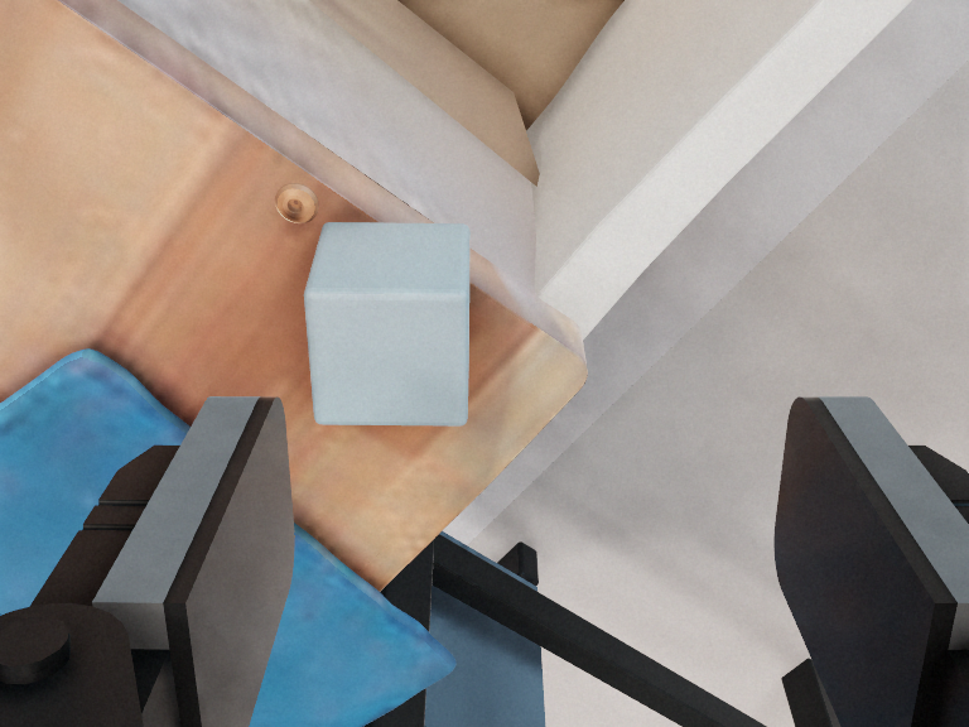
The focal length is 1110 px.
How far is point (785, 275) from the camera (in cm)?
78.6
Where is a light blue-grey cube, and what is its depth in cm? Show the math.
Location: (393, 341)
Edge pixels: (385, 425), (387, 223)
Apparent size = sqrt((387 - 385)^2 + (425 - 223)^2) = 202 px
Physical size ≈ 3.2 cm
Distance from the camera = focal length * physical size / apparent size = 1110 * 3.2 / 202 = 17.6 cm
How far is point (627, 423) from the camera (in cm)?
85.5
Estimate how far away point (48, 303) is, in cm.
18.9
